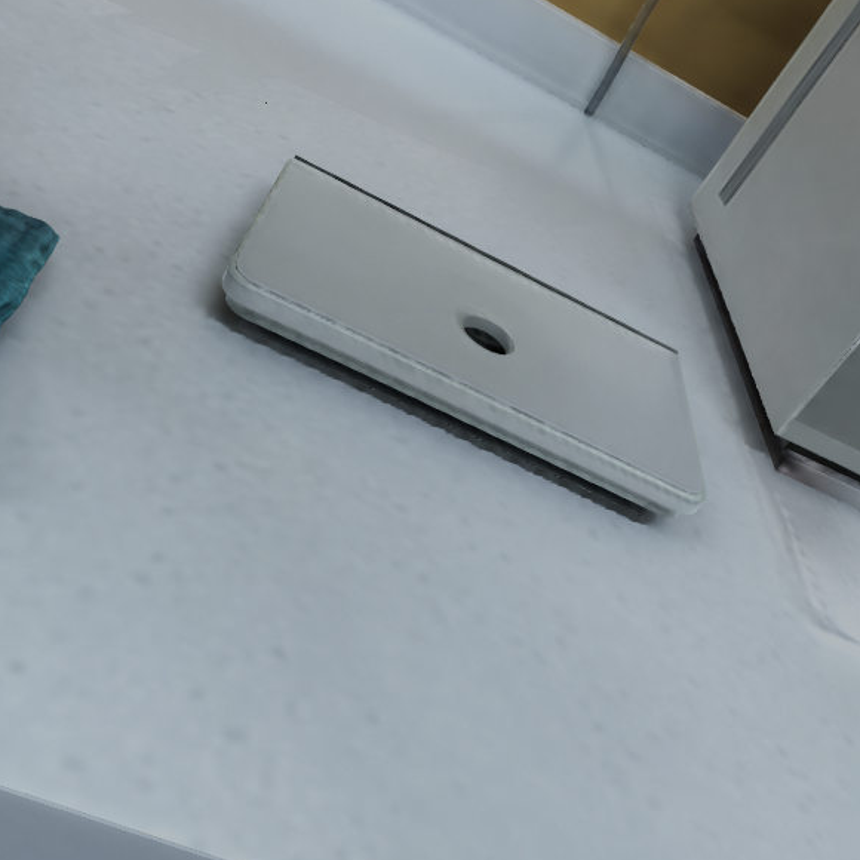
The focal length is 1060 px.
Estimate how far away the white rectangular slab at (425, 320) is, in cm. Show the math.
True size: about 17.8 cm
Edge pixels: (247, 229), (701, 462)
Size in pixels = sqrt((701 - 247)^2 + (462 - 229)^2) = 510 px
Depth = focal length * true size / size in pixels = 1060 * 17.8 / 510 = 37.0 cm
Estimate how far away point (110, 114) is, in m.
0.412
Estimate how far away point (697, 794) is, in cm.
29.1
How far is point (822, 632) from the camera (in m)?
0.387
